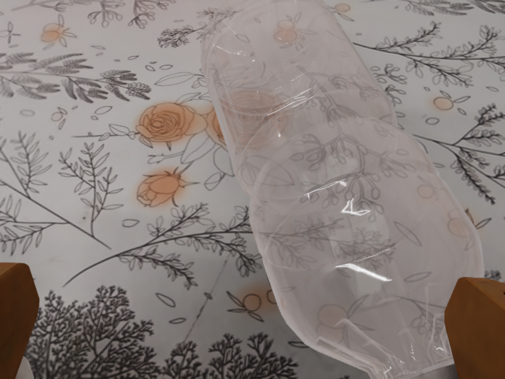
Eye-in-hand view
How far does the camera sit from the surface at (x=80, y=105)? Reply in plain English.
Depth: 225 millimeters.
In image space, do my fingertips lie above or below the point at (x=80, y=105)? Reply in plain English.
The fingertips appear below the point at (x=80, y=105) in the camera image.
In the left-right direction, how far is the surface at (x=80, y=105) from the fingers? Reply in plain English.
About 89 millimeters left, I think.
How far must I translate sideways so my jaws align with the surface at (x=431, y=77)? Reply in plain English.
Roughly 93 millimeters right for the surface at (x=431, y=77).
